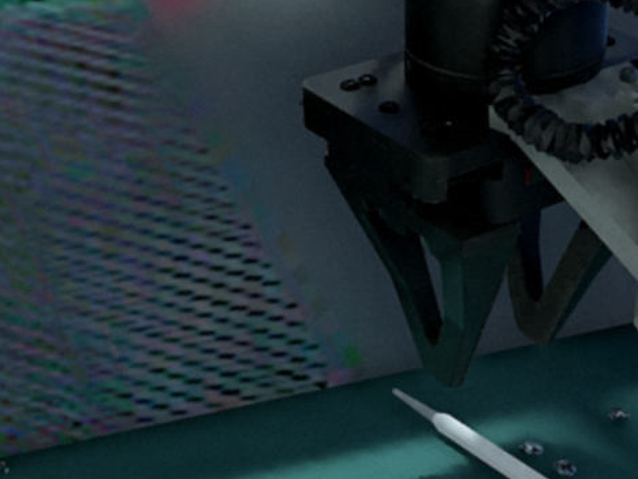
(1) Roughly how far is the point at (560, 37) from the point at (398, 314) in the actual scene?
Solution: around 16.1 cm
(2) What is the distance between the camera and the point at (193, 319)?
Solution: around 45.0 cm
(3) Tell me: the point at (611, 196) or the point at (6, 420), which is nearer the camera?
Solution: the point at (611, 196)
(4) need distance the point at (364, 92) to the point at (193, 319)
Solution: around 11.9 cm
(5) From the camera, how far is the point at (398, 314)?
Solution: around 48.0 cm
